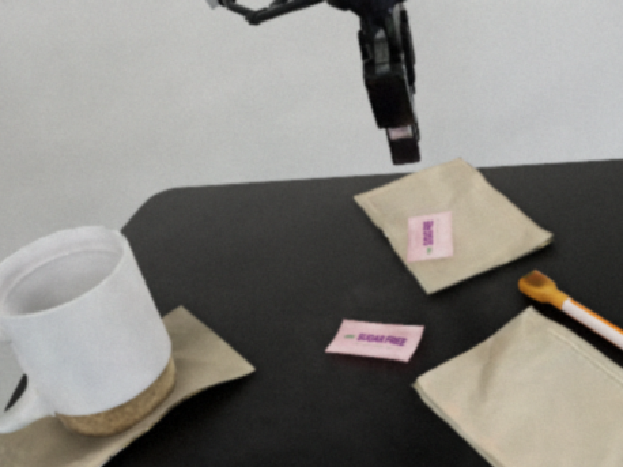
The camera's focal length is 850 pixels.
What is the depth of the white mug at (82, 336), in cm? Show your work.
Physical span ≈ 13.5 cm
Endpoints: (82, 226), (82, 437)
Span in the image = 437 - 226 = 211 px
Depth = focal length · physical span / span in the image = 850 · 13.5 / 211 = 54.4 cm
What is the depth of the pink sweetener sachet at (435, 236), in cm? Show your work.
Physical span ≈ 3.5 cm
Endpoints: (408, 237), (451, 236)
Span in the image = √((451 - 408)² + (237 - 236)²) = 43 px
Depth = focal length · physical span / span in the image = 850 · 3.5 / 43 = 69.2 cm
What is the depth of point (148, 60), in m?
1.376
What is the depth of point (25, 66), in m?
1.305
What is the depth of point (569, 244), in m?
0.644
